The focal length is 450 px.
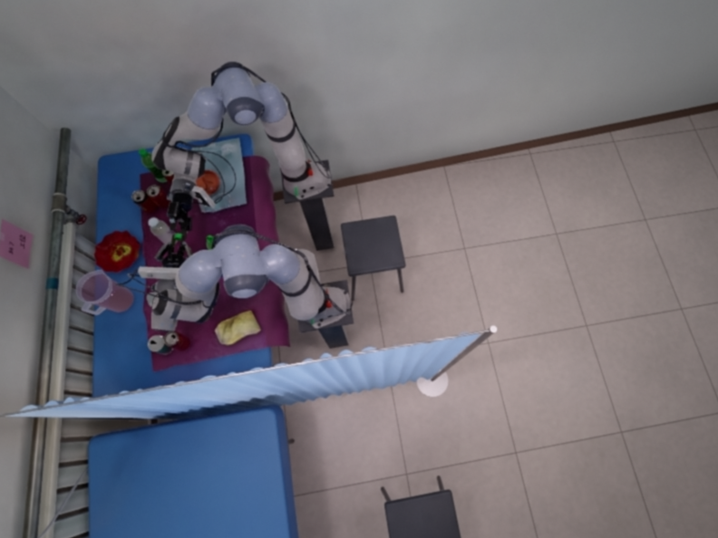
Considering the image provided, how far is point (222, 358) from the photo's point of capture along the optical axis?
188.4 cm

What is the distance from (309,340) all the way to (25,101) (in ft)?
5.506

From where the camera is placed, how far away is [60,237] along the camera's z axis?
185.3 cm

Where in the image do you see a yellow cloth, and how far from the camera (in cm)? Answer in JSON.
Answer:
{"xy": [248, 325], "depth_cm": 188.5}

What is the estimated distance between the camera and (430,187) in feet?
9.631

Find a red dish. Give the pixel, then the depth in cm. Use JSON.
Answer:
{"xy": [113, 254], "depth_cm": 205.3}

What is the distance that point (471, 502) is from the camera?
2.328m

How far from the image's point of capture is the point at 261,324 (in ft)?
6.301

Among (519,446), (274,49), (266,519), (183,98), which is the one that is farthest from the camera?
(519,446)

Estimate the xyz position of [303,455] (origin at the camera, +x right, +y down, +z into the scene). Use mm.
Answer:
(-289, 993, 2444)

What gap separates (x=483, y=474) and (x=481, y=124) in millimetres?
1968

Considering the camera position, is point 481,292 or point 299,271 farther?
point 481,292

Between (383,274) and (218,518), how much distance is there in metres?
1.527

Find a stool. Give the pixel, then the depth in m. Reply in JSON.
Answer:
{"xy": [362, 251], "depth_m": 2.325}

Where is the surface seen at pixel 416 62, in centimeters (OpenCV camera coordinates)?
(27.2, -95.5, 206.6)

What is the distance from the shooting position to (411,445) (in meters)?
2.432

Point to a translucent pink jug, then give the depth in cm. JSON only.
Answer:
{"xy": [101, 286], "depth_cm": 191.5}

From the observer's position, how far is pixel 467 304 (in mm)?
2670

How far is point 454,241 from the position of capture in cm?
280.6

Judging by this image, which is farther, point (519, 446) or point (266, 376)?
point (519, 446)

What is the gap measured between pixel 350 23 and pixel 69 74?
42.86 inches
